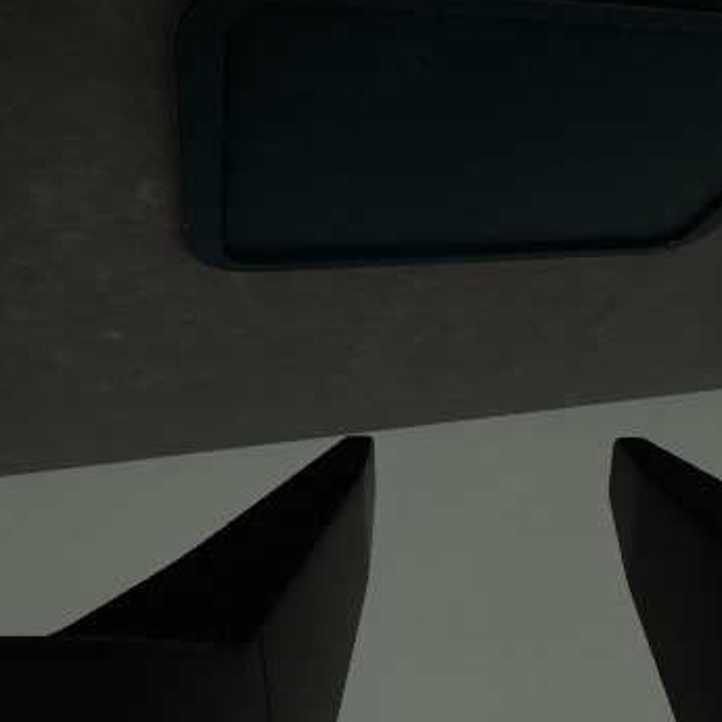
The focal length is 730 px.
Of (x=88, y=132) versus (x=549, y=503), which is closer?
(x=88, y=132)

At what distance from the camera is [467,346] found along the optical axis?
1.713 ft

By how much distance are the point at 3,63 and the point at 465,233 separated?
0.199m

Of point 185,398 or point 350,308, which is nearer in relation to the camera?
point 350,308

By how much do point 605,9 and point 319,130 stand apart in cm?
10.3

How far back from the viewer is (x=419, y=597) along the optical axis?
68.8 centimetres

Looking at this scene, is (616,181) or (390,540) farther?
(390,540)

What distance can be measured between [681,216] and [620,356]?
265 millimetres

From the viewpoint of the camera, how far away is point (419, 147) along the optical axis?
0.907 feet

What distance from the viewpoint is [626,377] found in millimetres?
682

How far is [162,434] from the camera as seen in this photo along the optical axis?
0.606 m

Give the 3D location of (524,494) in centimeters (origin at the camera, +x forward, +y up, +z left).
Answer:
(74.2, -13.9, -17.1)

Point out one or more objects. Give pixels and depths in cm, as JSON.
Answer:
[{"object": "dark teal rectangular slab", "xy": [271, 99], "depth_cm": 24.1}]

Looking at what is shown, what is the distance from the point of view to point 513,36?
0.746ft

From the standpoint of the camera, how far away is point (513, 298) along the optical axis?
0.450 meters

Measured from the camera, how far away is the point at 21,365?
43.2 cm

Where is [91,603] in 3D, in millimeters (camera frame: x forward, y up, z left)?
(644, -206, 226)

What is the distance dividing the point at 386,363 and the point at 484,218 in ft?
0.683
